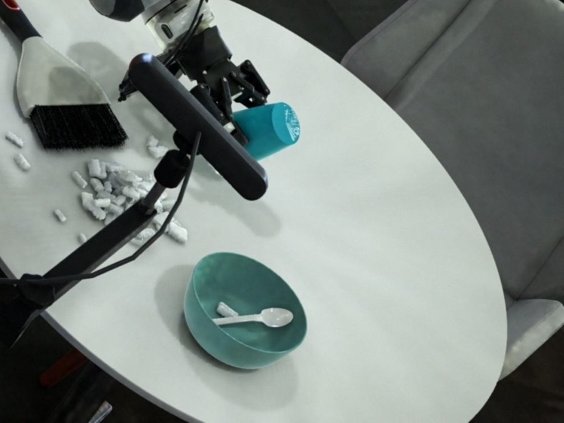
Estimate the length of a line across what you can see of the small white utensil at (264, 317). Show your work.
True size ≈ 9.0 cm
Opposite edges: (228, 317), (293, 317)
Size in the image = 293 − 228 = 65 px
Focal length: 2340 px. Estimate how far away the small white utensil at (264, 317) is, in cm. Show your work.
Depth = focal length × true size ÷ size in the image = 2340 × 9.0 ÷ 65 = 324.0 cm
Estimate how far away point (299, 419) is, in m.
3.050
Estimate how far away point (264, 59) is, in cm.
359.0
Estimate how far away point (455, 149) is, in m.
4.010
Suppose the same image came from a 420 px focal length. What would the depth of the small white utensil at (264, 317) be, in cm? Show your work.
Depth = focal length × true size ÷ size in the image = 420 × 9.0 ÷ 65 = 58.2 cm
